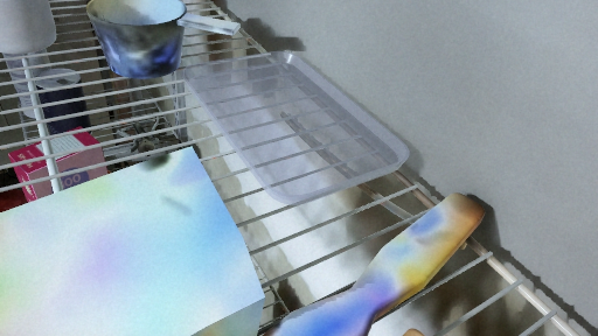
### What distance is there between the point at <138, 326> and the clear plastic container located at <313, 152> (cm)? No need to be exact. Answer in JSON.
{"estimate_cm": 21}

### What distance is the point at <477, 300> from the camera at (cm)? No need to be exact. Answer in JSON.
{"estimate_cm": 35}

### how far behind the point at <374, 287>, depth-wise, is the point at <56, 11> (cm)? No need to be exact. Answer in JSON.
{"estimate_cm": 173}

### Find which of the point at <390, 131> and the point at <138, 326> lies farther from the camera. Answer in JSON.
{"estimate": "point at <390, 131>"}

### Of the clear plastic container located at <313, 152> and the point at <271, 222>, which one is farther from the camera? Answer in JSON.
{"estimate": "point at <271, 222>"}

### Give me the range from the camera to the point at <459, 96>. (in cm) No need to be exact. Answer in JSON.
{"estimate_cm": 31}

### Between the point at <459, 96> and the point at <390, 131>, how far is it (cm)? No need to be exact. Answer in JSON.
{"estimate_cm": 9}

